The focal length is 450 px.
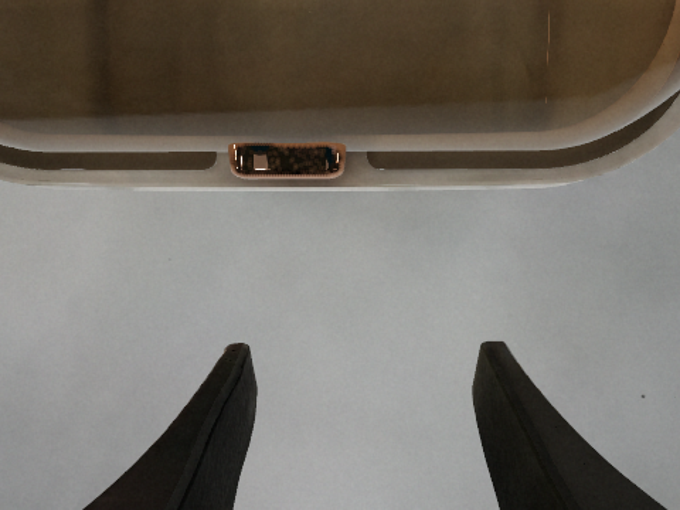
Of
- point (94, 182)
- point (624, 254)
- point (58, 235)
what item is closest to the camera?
point (94, 182)

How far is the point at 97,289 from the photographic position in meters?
0.336

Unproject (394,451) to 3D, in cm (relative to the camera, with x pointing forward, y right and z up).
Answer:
(33.3, 4.1, -14.4)

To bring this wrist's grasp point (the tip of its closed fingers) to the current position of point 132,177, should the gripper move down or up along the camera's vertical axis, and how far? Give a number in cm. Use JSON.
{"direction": "up", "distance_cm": 6.4}

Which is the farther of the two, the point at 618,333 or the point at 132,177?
the point at 618,333

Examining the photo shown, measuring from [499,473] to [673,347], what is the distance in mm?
284

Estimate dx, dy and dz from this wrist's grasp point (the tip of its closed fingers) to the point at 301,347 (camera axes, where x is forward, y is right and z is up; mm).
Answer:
(199, -35, -35)

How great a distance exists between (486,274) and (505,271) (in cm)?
1.3

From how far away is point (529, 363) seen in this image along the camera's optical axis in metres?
0.321

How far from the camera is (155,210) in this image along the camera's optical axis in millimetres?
329

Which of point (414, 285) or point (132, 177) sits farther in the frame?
point (414, 285)

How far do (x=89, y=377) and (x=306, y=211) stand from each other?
0.202m

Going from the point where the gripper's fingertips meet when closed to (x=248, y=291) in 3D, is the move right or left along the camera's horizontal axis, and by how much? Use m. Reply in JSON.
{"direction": "left", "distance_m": 0.073}

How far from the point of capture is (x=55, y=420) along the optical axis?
347mm

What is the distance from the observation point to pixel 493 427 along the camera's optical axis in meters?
0.114

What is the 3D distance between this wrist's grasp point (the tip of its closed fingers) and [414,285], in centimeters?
19.6

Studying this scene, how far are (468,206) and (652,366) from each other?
0.576 feet

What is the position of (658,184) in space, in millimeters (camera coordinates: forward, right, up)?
(306, 221, 49)

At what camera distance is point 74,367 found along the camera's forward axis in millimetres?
342

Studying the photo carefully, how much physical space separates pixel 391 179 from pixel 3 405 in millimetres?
349

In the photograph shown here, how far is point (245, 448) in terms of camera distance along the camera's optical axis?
4.89 inches

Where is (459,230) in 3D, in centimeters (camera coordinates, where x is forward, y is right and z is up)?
(31.7, 8.5, 1.8)

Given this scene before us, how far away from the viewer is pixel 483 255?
0.317 metres

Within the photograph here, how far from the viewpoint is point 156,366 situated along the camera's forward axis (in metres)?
0.338

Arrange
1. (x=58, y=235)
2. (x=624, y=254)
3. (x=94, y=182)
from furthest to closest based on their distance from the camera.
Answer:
(x=58, y=235) → (x=624, y=254) → (x=94, y=182)

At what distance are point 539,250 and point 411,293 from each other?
0.095 m

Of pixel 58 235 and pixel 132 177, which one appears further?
pixel 58 235
